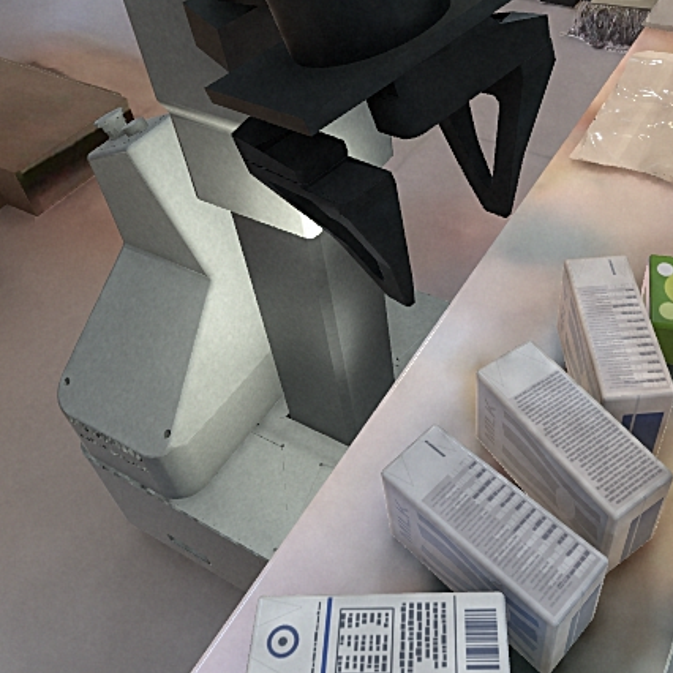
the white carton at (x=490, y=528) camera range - 34.1 cm
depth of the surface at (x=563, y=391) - 38.2 cm
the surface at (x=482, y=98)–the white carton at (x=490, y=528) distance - 191.8 cm
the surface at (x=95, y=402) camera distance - 104.6 cm
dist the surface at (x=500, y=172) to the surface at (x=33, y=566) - 123.8 cm
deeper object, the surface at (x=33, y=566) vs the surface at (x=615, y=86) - the surface at (x=33, y=566)
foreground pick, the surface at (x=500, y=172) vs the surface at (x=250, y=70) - the surface at (x=250, y=70)
